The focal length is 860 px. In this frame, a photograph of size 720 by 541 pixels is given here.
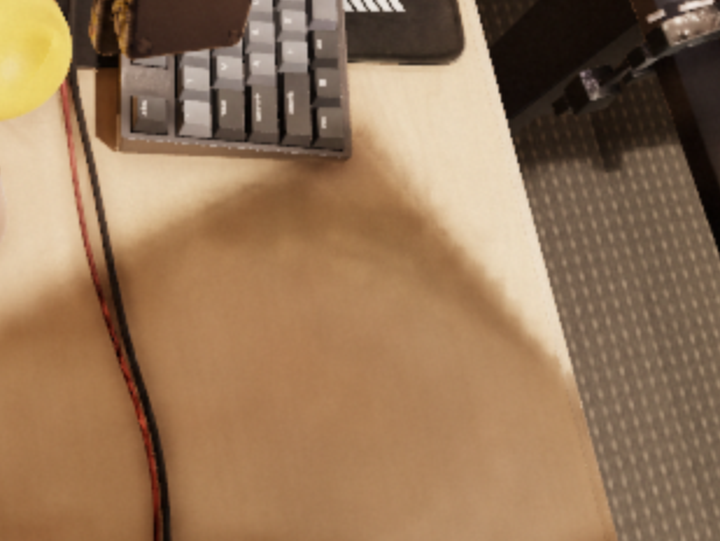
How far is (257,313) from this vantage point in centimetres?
47.2

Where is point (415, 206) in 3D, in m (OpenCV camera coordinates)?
(0.032, -0.039, 0.517)

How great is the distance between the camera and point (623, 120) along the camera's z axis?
1.539m

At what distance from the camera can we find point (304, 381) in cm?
47.2

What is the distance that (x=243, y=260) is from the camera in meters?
0.476

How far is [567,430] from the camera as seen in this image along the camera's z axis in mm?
517

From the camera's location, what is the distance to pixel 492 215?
532 millimetres

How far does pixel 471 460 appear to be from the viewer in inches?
19.45

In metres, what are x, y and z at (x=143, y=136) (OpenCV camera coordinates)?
(-0.113, -0.070, 0.442)

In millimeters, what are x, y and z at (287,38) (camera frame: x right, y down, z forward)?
(-42, -133, 485)

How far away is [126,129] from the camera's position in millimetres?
439

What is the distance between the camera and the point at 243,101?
18.12 inches
